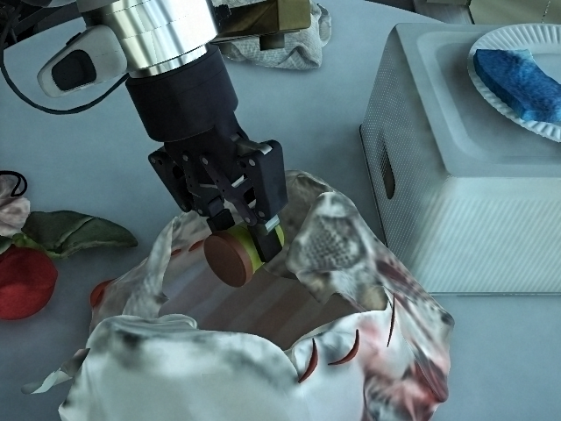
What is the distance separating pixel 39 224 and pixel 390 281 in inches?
14.66

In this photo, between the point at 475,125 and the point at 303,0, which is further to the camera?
the point at 475,125

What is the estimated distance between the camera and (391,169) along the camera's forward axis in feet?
2.232

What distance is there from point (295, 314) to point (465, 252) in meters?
0.180

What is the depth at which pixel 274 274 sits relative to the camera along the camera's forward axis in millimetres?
653

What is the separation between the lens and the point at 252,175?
0.442 m

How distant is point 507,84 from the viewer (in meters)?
0.612

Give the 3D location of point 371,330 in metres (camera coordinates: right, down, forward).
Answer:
(0.071, 0.094, 0.479)

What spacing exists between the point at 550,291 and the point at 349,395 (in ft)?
1.037

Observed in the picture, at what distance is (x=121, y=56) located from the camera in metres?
0.406

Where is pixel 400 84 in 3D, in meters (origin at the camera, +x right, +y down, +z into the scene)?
(0.130, -0.137, 0.663)

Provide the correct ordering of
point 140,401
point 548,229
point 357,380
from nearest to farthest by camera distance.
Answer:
1. point 140,401
2. point 357,380
3. point 548,229

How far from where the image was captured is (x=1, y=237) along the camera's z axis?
1.877 ft

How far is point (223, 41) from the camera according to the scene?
1.640ft

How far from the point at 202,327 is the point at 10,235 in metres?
0.233

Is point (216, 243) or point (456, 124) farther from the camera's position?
point (456, 124)

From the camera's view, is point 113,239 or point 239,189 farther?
point 113,239

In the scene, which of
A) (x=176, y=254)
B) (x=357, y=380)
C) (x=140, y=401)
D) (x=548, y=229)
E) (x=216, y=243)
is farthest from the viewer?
(x=176, y=254)

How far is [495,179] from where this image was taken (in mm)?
541

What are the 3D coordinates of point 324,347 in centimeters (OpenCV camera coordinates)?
(3.2, 10.0, 44.6)

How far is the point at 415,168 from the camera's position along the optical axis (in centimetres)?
60.6

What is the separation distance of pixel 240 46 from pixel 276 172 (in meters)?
0.500

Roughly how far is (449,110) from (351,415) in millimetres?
316
